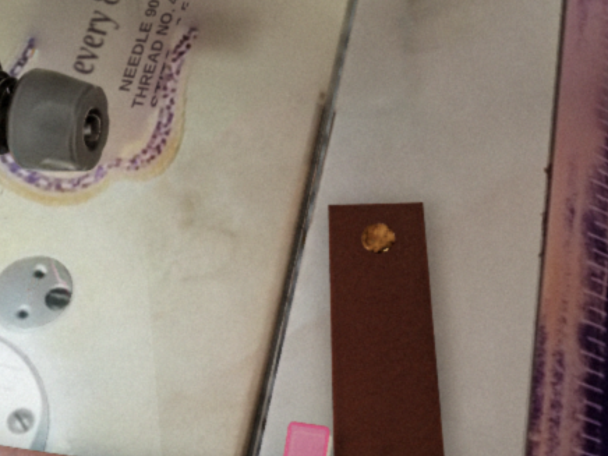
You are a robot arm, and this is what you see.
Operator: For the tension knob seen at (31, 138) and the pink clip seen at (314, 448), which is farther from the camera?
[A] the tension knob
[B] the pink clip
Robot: [B] the pink clip
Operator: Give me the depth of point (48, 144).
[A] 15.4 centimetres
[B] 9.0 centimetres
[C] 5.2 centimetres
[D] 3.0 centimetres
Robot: [A] 15.4 centimetres
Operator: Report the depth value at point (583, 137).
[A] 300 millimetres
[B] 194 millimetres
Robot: [A] 300 millimetres
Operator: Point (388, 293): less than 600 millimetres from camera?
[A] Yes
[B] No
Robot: [A] Yes
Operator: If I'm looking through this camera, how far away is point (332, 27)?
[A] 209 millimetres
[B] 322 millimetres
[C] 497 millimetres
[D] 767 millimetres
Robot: [B] 322 millimetres
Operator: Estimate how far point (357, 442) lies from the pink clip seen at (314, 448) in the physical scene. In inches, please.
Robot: 0.8 inches.
